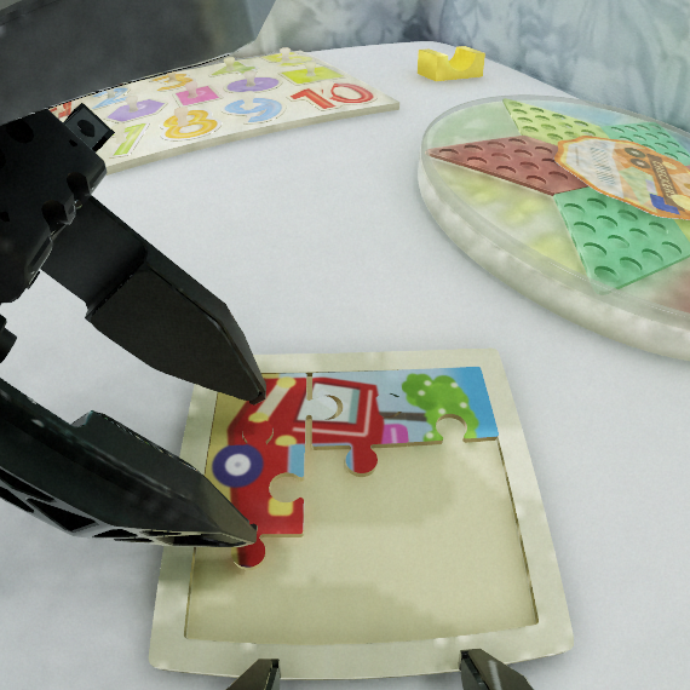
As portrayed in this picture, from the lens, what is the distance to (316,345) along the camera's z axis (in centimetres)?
19.0

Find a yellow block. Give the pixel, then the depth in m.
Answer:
(458, 69), 0.433 m

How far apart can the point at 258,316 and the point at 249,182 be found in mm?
118

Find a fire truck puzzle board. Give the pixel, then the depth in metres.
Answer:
(363,551), 0.131 metres

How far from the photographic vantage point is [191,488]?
0.09m

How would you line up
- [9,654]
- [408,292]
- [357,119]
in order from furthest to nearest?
[357,119]
[408,292]
[9,654]

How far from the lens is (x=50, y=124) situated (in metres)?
0.07

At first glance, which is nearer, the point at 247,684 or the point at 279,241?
the point at 247,684

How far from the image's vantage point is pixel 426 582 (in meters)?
0.12

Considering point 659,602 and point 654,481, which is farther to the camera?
point 654,481

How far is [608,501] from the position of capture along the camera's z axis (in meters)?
0.14

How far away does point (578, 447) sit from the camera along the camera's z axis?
0.15 metres

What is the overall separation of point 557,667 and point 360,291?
15.8cm

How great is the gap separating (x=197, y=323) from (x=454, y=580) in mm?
95

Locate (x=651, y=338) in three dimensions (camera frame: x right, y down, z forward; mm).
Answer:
(124, -1, 180)

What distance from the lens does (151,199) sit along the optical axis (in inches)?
10.72

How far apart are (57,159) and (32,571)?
0.12m

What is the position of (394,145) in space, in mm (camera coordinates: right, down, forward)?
(33, -132, 318)

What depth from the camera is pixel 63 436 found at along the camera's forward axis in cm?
7.2
